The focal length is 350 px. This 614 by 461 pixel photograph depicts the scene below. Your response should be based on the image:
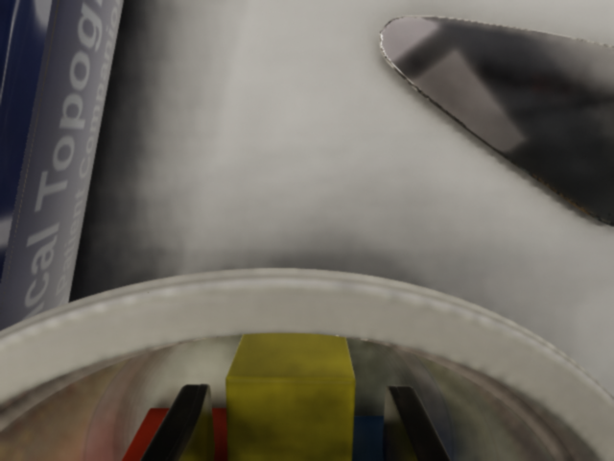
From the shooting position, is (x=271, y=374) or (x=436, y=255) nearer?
(x=271, y=374)

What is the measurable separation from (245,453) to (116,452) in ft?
0.181

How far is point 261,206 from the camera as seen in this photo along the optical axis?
0.342 feet

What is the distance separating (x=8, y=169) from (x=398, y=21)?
0.302 ft

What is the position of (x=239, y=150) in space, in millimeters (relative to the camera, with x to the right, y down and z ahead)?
(-19, -23, 101)

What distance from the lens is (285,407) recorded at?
0.267 feet

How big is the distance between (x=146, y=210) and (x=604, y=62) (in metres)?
0.135

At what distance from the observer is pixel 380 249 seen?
10.9cm

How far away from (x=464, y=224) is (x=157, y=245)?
0.093 metres

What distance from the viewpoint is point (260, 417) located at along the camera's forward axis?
82 mm

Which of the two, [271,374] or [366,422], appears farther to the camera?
[366,422]

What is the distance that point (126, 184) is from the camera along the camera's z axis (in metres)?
0.101

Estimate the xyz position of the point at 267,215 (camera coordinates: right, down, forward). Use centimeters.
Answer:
(-1.2, -0.4, 10.5)

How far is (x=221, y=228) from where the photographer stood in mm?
105

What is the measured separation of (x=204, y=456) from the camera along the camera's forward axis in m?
0.079

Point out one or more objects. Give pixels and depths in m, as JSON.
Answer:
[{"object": "silver utensil", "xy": [531, 83], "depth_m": 0.097}]

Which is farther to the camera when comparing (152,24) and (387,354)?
(387,354)

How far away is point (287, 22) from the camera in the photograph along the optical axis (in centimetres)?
9.5
